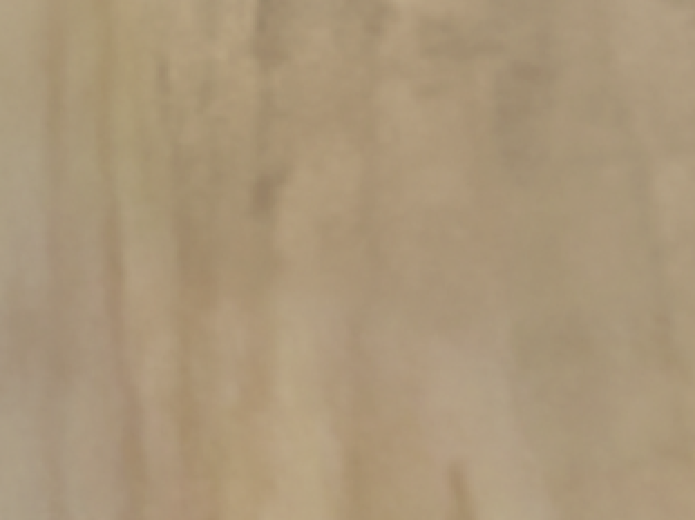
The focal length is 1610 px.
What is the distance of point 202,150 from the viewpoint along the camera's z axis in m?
0.299

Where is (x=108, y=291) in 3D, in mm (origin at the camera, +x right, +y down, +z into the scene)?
(-42, 5, 295)

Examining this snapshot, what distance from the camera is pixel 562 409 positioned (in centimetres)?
28.2

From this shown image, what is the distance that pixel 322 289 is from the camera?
11.45 inches

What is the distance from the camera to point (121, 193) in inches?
11.76

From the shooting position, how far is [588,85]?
0.293 meters

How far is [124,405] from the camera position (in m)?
0.290

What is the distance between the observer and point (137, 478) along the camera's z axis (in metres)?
0.287

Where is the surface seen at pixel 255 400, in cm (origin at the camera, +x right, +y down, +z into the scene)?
(-1.6, 2.5, 28.8)

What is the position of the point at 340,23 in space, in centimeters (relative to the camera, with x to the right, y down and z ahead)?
(-0.1, -4.4, 30.1)

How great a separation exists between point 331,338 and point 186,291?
1.08 inches

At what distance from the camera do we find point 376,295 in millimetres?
290

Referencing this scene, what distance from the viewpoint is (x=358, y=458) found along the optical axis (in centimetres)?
28.4
